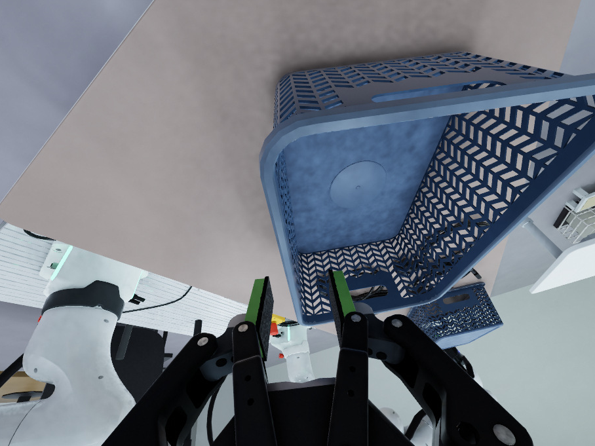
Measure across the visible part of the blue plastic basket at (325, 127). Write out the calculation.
Real size ≈ 22.5 cm
Edges: (441, 53), (468, 271)
Size in pixels = sqrt((468 - 441)^2 + (271 - 53)^2) = 220 px
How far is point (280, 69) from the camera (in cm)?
19.2
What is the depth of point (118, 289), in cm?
47.9
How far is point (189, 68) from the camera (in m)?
0.18
